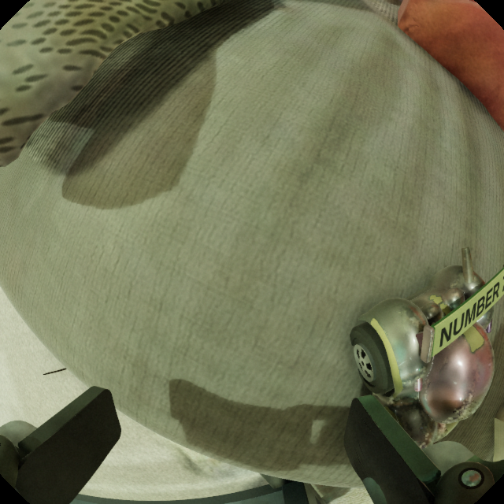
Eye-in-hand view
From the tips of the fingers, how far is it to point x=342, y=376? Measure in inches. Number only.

1.8

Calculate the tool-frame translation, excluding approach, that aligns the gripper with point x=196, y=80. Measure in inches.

left by 1.0, then up by 6.1

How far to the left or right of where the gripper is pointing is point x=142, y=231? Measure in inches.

left by 1.6

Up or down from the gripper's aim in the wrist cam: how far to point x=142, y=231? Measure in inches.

up by 2.5

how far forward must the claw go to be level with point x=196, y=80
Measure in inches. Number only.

1.5

